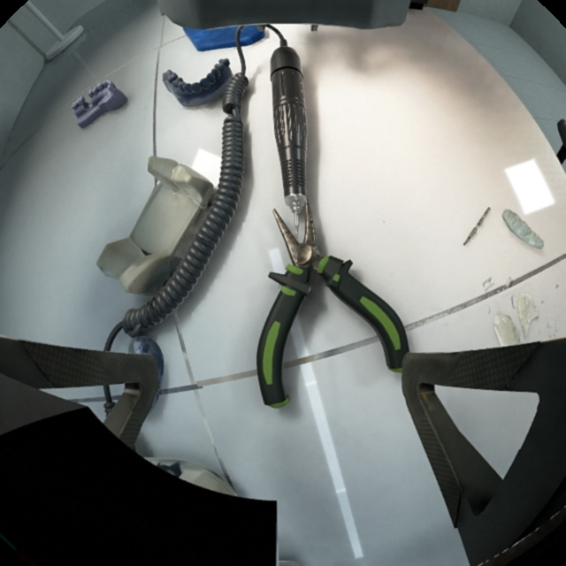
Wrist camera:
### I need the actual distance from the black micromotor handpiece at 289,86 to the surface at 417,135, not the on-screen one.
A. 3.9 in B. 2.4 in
A. 3.9 in

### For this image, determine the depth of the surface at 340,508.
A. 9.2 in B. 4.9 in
B. 4.9 in

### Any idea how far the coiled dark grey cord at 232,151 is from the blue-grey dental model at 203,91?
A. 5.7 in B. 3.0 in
B. 3.0 in

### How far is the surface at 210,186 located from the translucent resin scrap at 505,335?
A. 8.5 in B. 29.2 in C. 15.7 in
A. 8.5 in

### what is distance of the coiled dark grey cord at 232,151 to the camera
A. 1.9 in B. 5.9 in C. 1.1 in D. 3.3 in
B. 5.9 in

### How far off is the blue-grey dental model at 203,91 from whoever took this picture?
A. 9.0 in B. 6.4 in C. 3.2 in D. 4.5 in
B. 6.4 in

